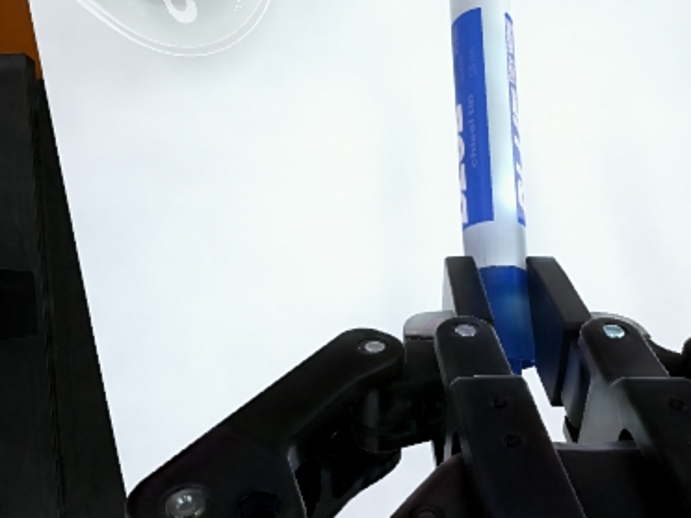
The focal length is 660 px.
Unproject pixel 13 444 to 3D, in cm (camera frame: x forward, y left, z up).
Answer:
(84.0, 41.4, -23.6)

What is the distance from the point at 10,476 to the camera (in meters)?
0.837

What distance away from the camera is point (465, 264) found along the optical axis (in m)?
0.161

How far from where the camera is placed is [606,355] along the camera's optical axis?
0.382 feet

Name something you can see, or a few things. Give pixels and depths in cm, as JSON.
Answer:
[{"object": "blue marker", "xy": [478, 8], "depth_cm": 18.7}]

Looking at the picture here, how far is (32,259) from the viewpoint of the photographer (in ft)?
2.800

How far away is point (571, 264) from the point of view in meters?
0.297

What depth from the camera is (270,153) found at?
306 millimetres

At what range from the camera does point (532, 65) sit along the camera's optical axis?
11.95 inches

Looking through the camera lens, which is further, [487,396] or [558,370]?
[558,370]

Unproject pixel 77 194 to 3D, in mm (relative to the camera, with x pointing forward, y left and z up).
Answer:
(308, 119, 28)

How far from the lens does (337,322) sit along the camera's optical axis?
29.9 cm

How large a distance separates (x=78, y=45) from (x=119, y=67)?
2.1 centimetres

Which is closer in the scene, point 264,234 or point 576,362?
point 576,362

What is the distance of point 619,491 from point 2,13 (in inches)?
42.57

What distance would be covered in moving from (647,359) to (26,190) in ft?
2.870

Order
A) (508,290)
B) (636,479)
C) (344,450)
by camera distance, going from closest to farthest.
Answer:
(636,479)
(344,450)
(508,290)

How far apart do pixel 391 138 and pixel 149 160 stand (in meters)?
0.109
